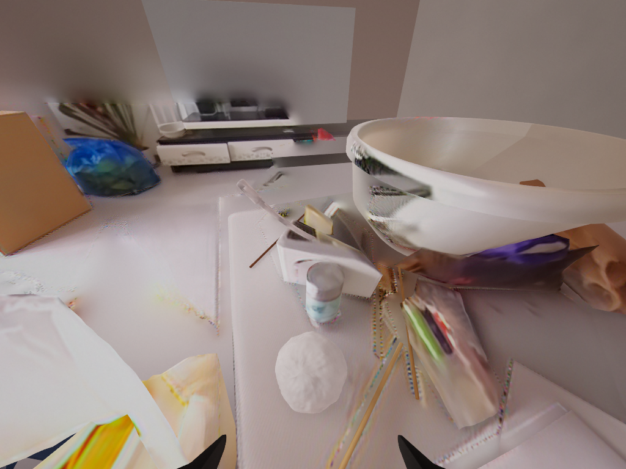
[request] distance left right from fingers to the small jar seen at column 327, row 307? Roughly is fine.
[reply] Right by 2 centimetres.
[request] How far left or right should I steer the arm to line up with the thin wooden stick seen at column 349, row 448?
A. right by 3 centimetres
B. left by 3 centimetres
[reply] A
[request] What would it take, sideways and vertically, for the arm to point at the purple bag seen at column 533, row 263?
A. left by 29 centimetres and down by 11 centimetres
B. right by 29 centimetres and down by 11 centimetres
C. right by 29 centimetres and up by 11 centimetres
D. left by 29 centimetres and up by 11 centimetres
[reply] C
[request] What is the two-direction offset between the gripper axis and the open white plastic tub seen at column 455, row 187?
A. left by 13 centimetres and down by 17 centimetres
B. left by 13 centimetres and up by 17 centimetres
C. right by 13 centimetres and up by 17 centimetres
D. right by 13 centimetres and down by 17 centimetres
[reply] C
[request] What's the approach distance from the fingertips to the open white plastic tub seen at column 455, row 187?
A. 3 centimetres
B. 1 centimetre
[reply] A
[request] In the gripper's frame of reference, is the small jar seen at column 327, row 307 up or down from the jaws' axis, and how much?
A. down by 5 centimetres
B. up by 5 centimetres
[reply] B
